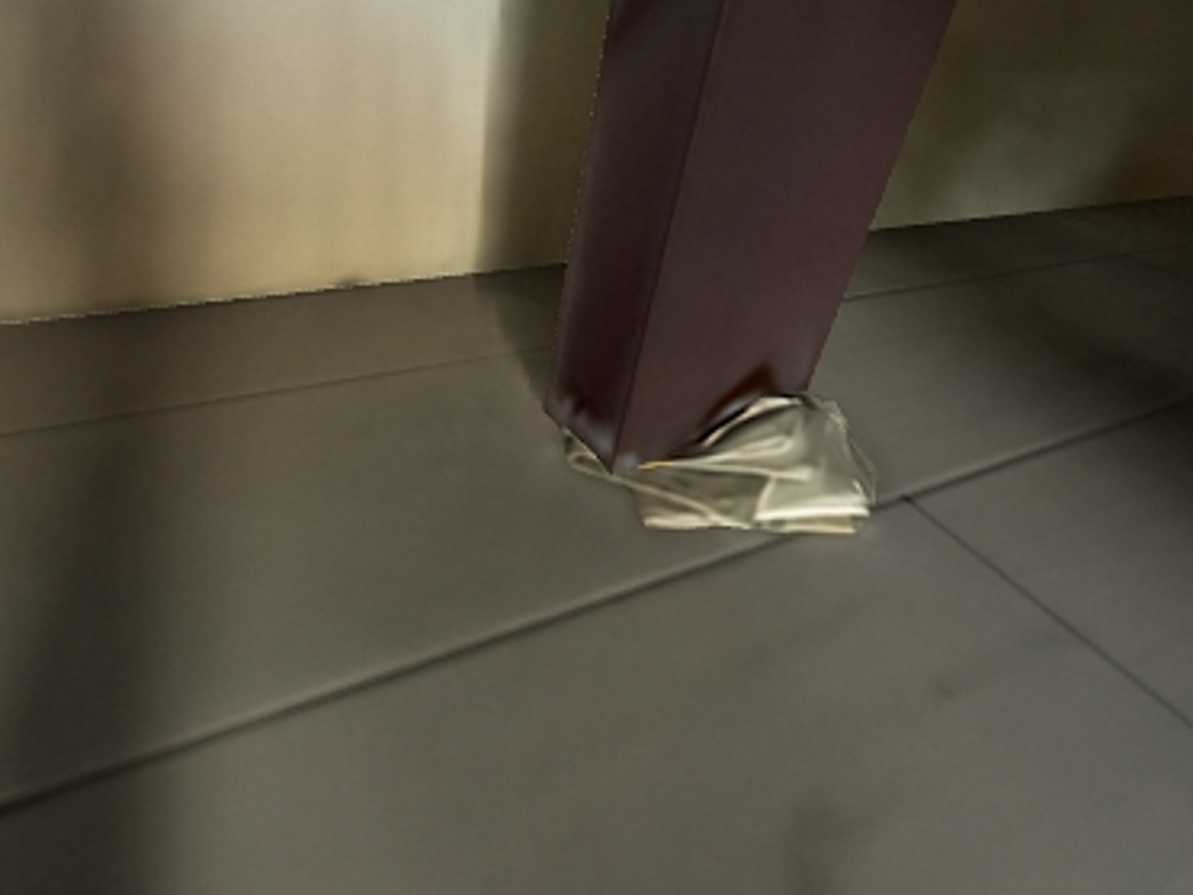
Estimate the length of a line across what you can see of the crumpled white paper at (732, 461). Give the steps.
Actual span ~ 13.4 cm
Edges: (568, 461), (871, 461)
Span in the image = 871 - 568 = 303 px
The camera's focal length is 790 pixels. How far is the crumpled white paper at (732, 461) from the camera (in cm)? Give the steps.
Depth = focal length * actual span / span in the image = 790 * 13.4 / 303 = 34.9 cm
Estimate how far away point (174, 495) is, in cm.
28.5
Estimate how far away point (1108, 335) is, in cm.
51.8
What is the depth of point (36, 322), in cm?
36.4
